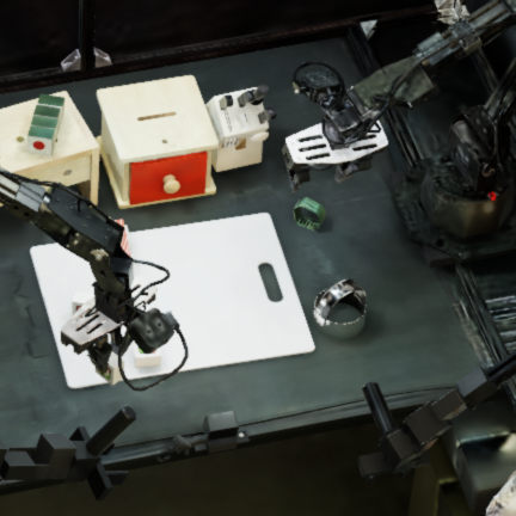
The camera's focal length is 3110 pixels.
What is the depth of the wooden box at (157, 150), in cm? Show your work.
True size: about 18.4 cm
Edge pixels: (147, 81), (166, 201)
Size in the image = sqrt((166 - 147)^2 + (201 - 81)^2) = 121 px
Distance = focal length * true size / size in the image = 3110 * 18.4 / 121 = 472.9 cm
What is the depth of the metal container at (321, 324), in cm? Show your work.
True size: about 8.5 cm
Edge pixels: (339, 281), (339, 338)
Size in the image = 338 - 281 = 57 px
Distance = focal length * true size / size in the image = 3110 * 8.5 / 57 = 463.8 cm
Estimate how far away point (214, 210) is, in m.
4.625
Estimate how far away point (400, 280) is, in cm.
453.6
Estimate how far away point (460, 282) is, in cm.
452.6
